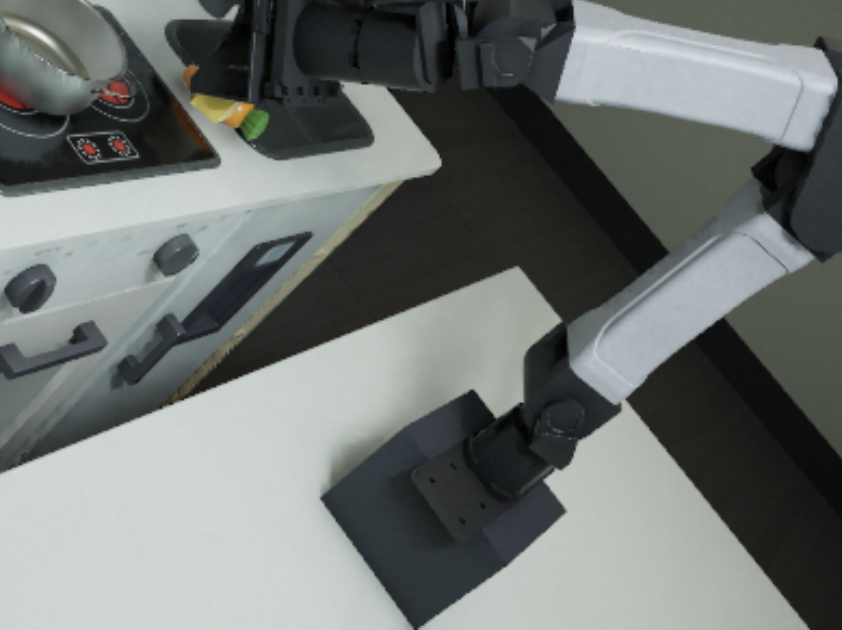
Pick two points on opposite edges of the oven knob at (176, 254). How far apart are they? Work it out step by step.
Actual span ≈ 4.0 cm
Opposite edges: (158, 268), (194, 241)
Span in pixels = √((194 - 158)² + (268 - 241)²) = 45 px
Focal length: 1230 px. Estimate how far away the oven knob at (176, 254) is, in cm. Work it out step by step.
Distance from the camera = focal length · actual span / span in pixels = 1230 · 4.0 / 45 = 109.3 cm
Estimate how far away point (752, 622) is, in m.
1.489
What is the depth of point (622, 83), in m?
0.840
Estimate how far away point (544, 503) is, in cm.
110.3
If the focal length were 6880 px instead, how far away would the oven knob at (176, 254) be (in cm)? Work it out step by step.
Distance from the camera = focal length · actual span / span in pixels = 6880 · 4.0 / 45 = 611.6 cm
